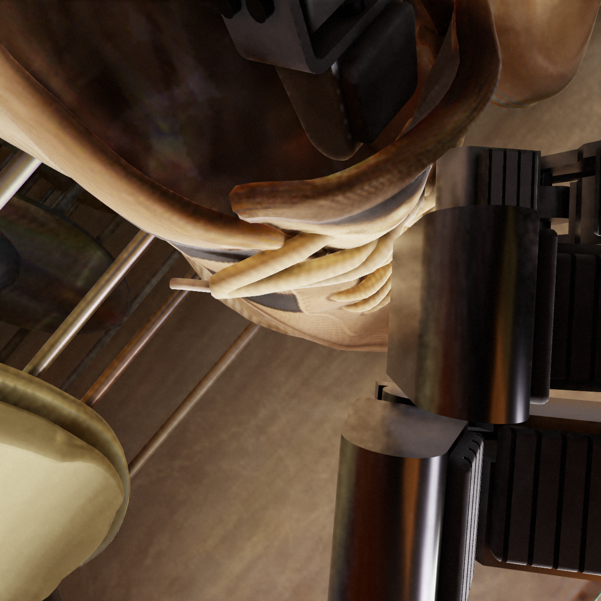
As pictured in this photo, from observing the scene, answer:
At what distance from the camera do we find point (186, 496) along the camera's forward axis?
298 mm

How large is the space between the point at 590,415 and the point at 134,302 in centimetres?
36.8

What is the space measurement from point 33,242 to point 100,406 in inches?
8.48

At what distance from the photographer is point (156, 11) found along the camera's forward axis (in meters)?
0.123

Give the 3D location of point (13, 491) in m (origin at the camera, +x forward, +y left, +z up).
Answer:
(0.163, 0.120, -0.080)

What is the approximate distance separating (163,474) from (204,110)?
0.286 m

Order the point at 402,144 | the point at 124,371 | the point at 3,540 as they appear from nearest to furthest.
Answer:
the point at 402,144
the point at 3,540
the point at 124,371

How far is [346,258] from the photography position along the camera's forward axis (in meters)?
0.103

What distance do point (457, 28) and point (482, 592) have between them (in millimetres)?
223

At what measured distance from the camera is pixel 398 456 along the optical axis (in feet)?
0.137

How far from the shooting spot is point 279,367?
1.008ft

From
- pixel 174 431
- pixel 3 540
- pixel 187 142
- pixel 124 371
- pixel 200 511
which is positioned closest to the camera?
pixel 187 142

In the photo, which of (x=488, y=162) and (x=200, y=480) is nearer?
(x=488, y=162)

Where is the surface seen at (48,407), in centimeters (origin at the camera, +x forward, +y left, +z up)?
(18.9, 12.2, -5.2)

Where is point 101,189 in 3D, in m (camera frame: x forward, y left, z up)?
(0.077, 0.039, 0.022)

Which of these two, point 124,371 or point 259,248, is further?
point 124,371

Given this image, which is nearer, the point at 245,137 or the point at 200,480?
the point at 245,137

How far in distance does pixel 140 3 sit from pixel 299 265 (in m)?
0.098

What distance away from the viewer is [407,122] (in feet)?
0.344

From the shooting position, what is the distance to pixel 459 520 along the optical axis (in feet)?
0.145

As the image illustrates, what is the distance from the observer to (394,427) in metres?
0.052

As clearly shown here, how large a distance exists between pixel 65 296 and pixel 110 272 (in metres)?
0.117

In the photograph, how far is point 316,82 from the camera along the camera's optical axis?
0.071 m
